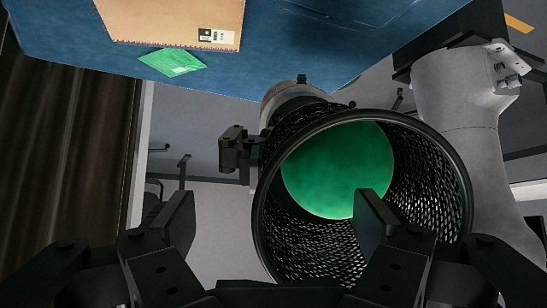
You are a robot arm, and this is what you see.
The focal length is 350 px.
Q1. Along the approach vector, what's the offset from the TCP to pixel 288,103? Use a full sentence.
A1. Only counting the approach direction, pixel 288,103 is forward of the fingertip plane by 16.7 centimeters.

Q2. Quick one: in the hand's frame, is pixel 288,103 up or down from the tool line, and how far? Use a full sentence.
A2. The TCP, moving up or down in the gripper's frame to center on pixel 288,103, needs to go 2.6 centimeters up.

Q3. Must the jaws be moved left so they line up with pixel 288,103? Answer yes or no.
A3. no

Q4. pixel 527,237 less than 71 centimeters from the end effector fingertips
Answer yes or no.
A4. yes

